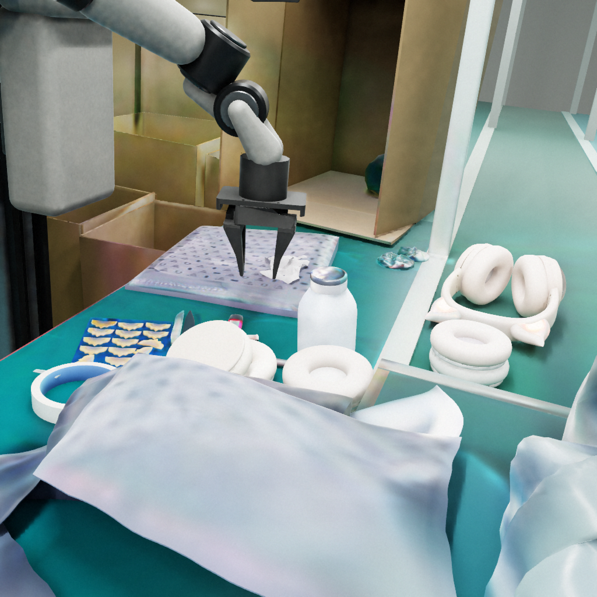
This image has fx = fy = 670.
How far is the long thin bar at (459, 385) from the white cat ear headphones at (487, 260) (centimetres)? Digits only.
Answer:
37.5
What is the depth value of the white cat ear headphones at (487, 260) (centimetres)? Digits only.
Answer:
97.4
Which is the more distant of the long thin bar at (459, 385) and pixel (501, 194)?
Answer:
pixel (501, 194)
Which is farther from the spot the photo was taken from, pixel (286, 478) or pixel (229, 292)?
Answer:
pixel (229, 292)
From the camera, how far is pixel (228, 102) (centimetres)? Digits only.
Answer:
71.6
Are the camera and the crumpled white sheet at (291, 269) separated by more than 200 centimetres?
Answer:
No
Give me the direct distance from pixel (358, 570) to the crumpled white sheet at (291, 269). Report lengths in centimetres. Digits only.
Answer:
67.2
